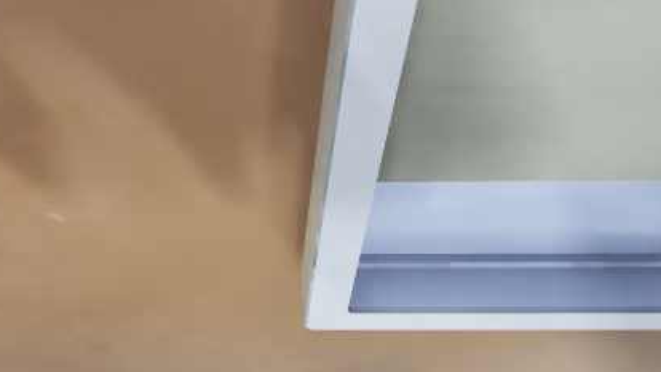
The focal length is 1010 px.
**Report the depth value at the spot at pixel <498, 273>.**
0.236m from the camera.

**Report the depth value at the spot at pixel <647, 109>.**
0.171m, roughly.

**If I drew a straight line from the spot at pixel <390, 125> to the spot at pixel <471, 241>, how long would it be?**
0.068m

